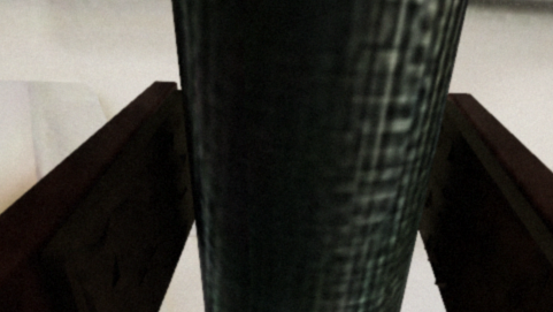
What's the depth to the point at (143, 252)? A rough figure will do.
2 in
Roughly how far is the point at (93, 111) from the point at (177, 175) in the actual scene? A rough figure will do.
4 in
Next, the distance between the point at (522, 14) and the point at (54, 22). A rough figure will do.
4 in
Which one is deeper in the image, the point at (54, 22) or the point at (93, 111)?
The point at (93, 111)
